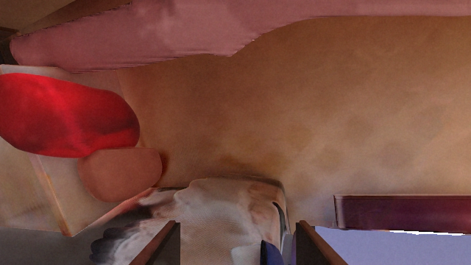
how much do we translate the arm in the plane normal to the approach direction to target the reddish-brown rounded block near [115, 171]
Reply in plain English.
0.224 meters to the left and 0.003 meters up, then it's aligned.
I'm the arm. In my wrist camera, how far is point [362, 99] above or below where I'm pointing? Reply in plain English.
I'd say 0.134 meters up.
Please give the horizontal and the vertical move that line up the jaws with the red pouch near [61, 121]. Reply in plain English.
0.264 meters to the left and 0.091 meters up, roughly.
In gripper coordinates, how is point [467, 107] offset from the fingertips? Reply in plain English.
Approximately 0.364 meters to the right, 0.113 meters up and 0.184 meters forward.
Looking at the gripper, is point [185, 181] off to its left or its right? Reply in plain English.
It's left for point [185, 181].
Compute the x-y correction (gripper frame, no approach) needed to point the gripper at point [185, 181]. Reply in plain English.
The in-plane displacement from the gripper axis to point [185, 181] amounts to 0.134 meters to the left and 0.049 meters down.
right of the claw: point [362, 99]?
yep
